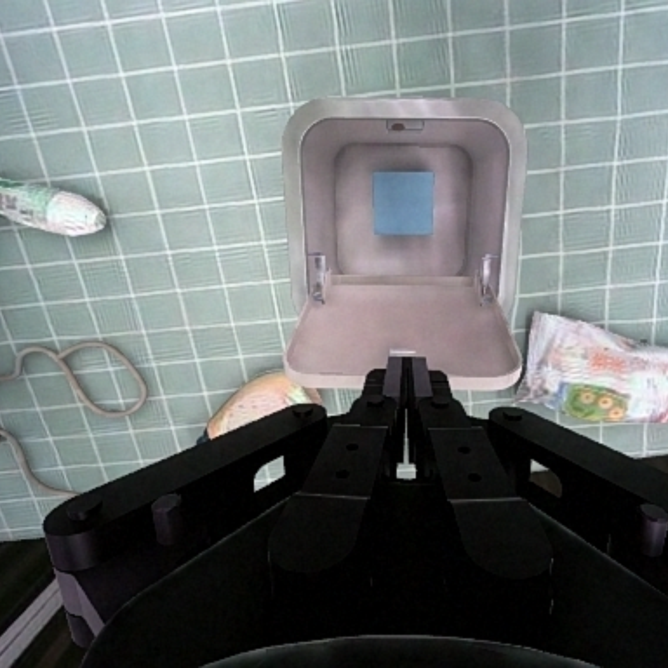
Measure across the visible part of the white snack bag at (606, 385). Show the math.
Actual span ≈ 9.0 cm
Edges: (598, 420), (619, 335)
Span in the image = sqrt((619 - 598)^2 + (420 - 335)^2) = 88 px
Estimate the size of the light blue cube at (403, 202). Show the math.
Actual span ≈ 5.0 cm
Edges: (403, 172), (403, 234)
Span in the image = 234 - 172 = 62 px
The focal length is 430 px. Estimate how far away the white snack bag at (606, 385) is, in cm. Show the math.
Distance = focal length * actual span / span in the image = 430 * 9.0 / 88 = 44.0 cm
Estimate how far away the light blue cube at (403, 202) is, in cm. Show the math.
Distance = focal length * actual span / span in the image = 430 * 5.0 / 62 = 34.7 cm
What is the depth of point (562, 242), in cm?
42.7
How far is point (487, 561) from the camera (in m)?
0.056
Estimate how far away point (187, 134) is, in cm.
40.0
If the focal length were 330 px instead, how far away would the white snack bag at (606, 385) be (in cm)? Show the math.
Distance = focal length * actual span / span in the image = 330 * 9.0 / 88 = 33.8 cm
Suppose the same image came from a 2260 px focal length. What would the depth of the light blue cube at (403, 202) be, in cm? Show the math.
Distance = focal length * actual span / span in the image = 2260 * 5.0 / 62 = 182.3 cm
